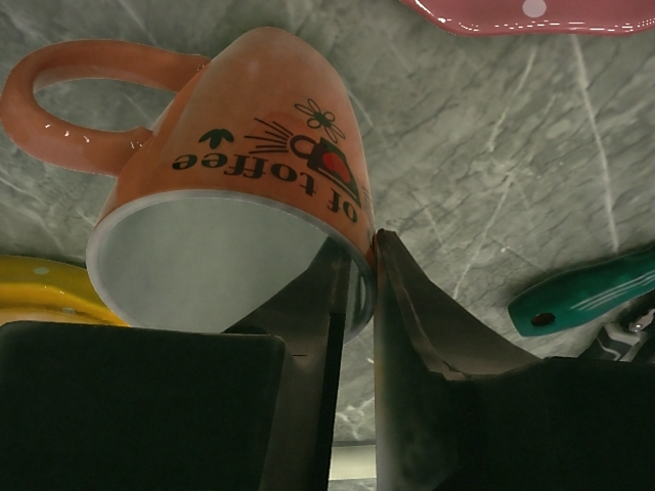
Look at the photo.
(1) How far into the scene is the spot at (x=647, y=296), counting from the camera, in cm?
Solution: 30.2 cm or so.
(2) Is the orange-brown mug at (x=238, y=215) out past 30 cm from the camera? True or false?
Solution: false
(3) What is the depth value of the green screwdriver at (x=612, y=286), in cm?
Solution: About 26.3 cm from the camera.
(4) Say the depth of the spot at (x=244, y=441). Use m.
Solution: It's about 0.032 m away.
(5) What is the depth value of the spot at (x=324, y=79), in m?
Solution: It's 0.157 m away.
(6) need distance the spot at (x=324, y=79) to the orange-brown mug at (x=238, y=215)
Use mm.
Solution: Roughly 56 mm in a straight line.
